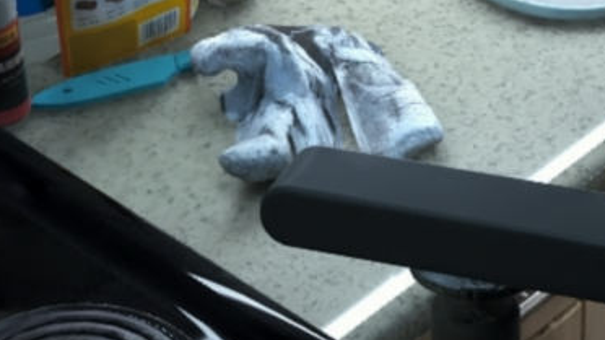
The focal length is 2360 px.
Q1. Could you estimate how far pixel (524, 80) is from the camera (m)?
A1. 1.70 meters

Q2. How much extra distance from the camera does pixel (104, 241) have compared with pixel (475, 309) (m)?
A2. 0.53 meters

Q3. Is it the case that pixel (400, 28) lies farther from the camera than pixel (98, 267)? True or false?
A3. True

